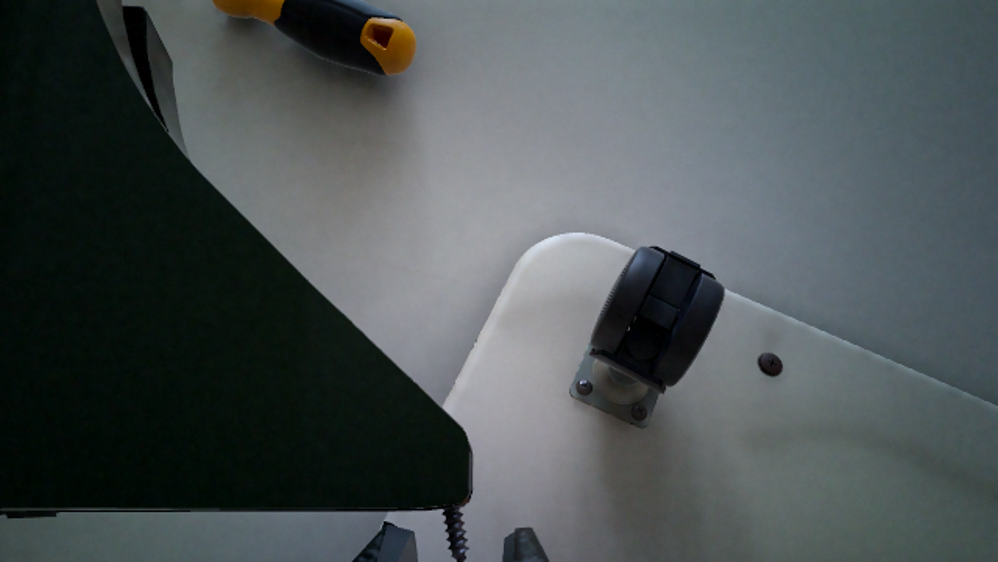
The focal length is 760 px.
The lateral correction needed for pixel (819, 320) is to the right.
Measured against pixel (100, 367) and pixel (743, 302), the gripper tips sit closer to pixel (100, 367).
